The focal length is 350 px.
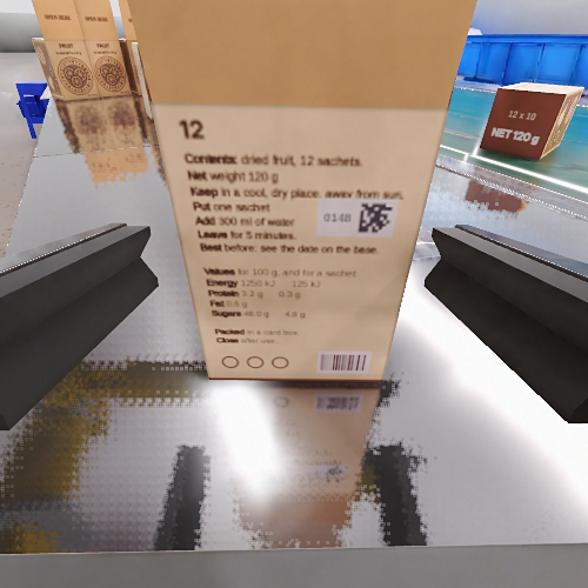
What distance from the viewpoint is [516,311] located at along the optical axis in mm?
76

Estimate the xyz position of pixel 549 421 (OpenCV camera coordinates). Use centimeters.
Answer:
(9.9, 5.0, 13.2)

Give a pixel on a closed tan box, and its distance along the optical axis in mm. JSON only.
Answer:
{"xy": [521, 113], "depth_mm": 416}

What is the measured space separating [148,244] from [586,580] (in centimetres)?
26.0

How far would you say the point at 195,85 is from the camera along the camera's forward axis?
8.2 centimetres

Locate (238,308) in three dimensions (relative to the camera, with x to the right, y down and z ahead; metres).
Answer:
(-0.020, 0.005, 0.123)

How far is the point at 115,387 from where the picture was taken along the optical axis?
0.145 metres

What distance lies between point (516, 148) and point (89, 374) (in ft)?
1.675

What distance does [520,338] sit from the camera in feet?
0.234

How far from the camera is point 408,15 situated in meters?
0.073

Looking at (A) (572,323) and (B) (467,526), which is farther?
(B) (467,526)

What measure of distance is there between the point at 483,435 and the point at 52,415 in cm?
16.3

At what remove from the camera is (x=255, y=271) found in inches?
4.47

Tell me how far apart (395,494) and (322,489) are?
0.077 ft

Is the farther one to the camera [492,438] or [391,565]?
[492,438]

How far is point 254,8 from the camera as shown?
7.3 cm

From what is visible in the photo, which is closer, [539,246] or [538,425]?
[538,425]

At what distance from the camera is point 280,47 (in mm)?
77
